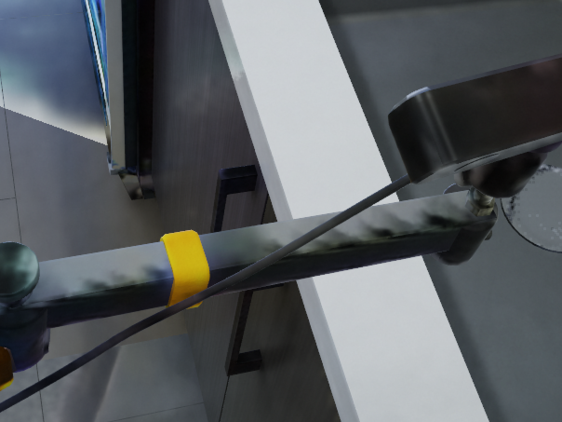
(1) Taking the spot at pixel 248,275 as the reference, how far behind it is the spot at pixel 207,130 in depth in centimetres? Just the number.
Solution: 63.2
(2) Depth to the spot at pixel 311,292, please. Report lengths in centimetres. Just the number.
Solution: 66.5
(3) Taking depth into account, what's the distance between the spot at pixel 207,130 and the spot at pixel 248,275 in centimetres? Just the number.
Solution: 64.7
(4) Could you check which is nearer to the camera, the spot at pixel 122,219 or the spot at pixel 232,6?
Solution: spot at pixel 232,6
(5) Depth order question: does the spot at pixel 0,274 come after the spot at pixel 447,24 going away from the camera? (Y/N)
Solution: N.
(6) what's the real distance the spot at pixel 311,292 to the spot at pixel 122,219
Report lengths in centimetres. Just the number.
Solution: 105.9
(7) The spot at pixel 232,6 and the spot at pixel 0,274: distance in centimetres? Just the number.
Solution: 49.2
